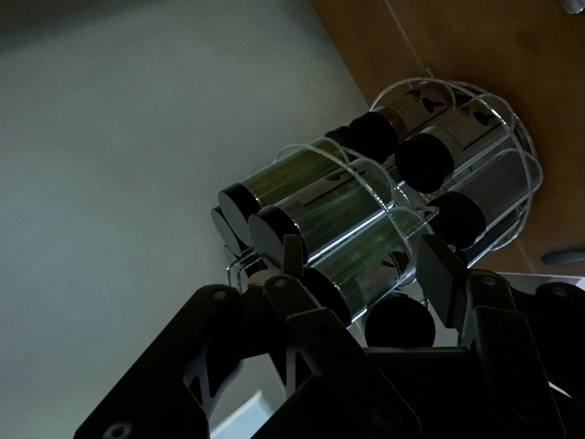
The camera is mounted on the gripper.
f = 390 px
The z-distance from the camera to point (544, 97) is two hundred ninety-six millimetres.
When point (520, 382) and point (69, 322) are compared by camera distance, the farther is point (69, 322).
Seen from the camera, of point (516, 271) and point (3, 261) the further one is point (516, 271).
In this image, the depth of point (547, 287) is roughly one hundred seventeen millimetres.
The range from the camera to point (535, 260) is three hundred eighty-nine millimetres.
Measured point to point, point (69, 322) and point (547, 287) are three hundred fifty-five millimetres apart.
